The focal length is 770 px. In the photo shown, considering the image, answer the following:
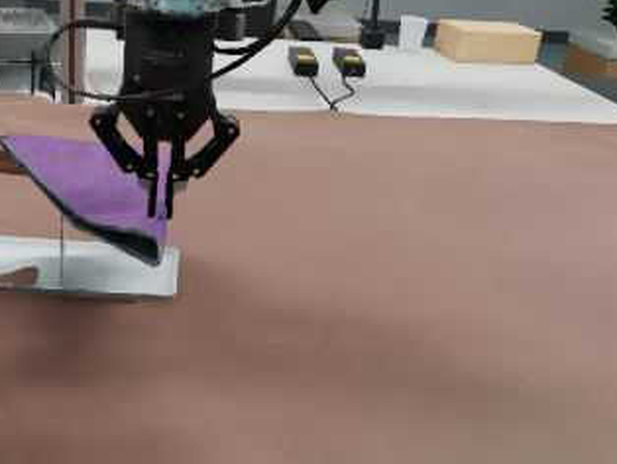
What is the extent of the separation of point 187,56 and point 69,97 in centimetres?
75.4

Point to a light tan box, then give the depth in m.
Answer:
[456, 44], 2.017 m

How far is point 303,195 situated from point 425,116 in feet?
1.698

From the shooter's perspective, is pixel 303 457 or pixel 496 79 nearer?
pixel 303 457

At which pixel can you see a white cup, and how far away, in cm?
(417, 28), 203.0 cm

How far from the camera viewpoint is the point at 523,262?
1.001 metres

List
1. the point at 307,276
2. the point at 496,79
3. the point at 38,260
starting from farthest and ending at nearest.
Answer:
the point at 496,79
the point at 307,276
the point at 38,260

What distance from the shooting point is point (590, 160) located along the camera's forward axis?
1.407m

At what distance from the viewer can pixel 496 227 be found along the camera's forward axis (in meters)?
1.090

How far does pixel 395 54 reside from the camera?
204.3 centimetres

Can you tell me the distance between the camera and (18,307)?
2.440 feet

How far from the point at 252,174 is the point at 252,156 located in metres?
0.072

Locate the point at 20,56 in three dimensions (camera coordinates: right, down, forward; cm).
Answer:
(-51.2, -31.4, 133.9)

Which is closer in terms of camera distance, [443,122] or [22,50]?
[22,50]

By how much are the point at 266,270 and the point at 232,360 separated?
0.183 m

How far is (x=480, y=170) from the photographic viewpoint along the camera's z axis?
1291 mm

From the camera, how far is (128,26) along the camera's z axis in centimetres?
60.6

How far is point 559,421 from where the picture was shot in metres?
0.714

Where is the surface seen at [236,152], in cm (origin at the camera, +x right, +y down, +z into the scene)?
(-11.3, -12.6, 121.6)
